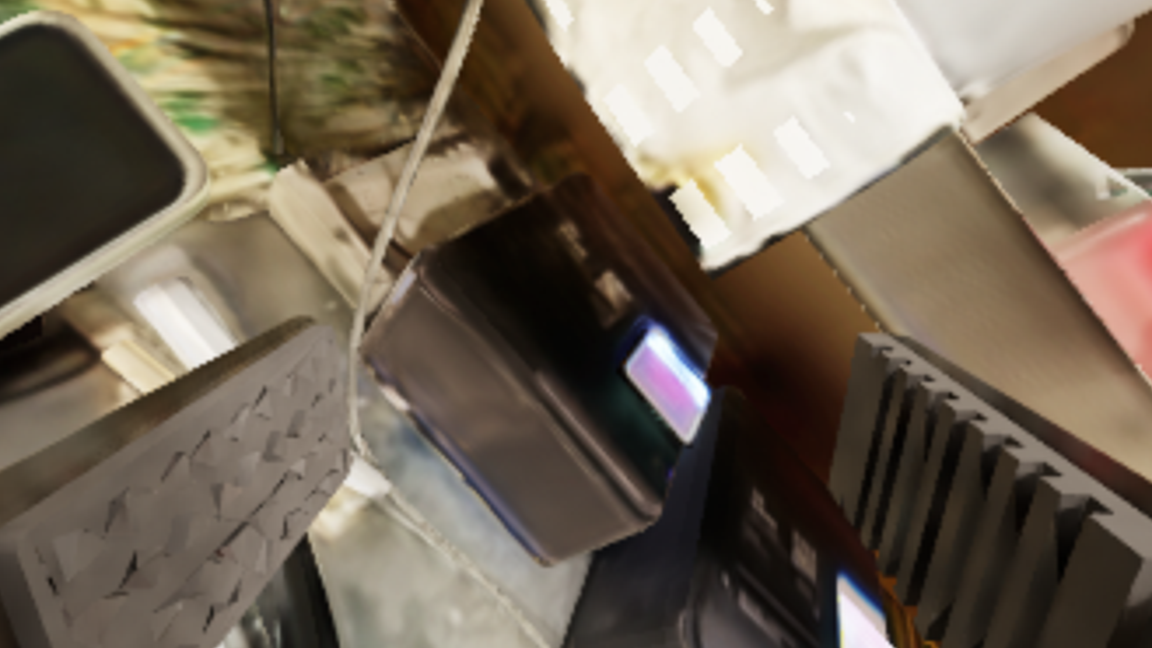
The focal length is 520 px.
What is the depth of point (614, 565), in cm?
31.0
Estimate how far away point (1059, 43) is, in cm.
12.4
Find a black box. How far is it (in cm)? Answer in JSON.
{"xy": [590, 376], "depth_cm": 27.3}
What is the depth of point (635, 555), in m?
0.301
